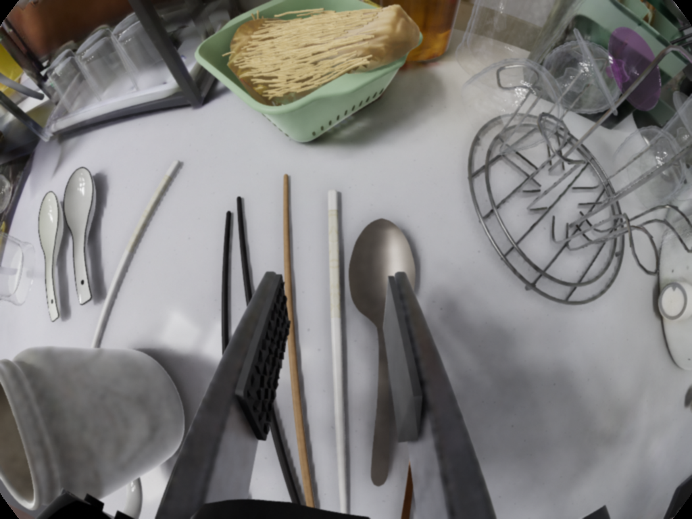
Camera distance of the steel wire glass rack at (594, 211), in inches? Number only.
5.4
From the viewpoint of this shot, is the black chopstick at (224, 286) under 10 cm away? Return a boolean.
false
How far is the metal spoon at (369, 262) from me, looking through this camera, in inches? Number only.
6.4
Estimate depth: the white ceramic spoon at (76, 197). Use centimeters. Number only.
17.8
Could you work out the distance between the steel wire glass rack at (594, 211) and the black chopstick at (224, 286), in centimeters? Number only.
24.1
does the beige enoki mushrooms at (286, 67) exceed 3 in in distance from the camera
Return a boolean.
true
